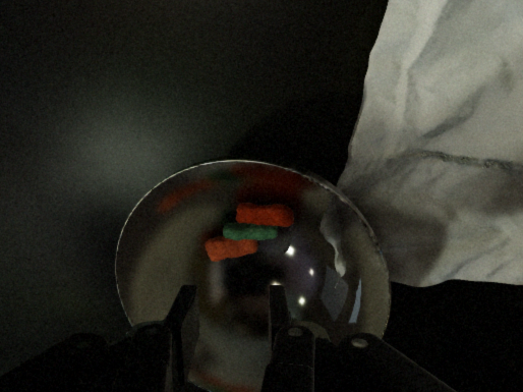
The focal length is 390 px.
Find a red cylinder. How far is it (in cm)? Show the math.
Pixel: (283, 216)
Opposite edges: (237, 212), (292, 216)
Size in pixels = √((292 - 237)² + (216 - 212)²) = 55 px
Real size ≈ 3.0 cm
Distance = focal length · real size / size in pixels = 390 · 3.0 / 55 = 21.3 cm
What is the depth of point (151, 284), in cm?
20.3
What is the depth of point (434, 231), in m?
0.20
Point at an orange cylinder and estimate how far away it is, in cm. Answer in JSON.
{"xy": [218, 249], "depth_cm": 21.8}
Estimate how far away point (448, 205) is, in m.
0.19
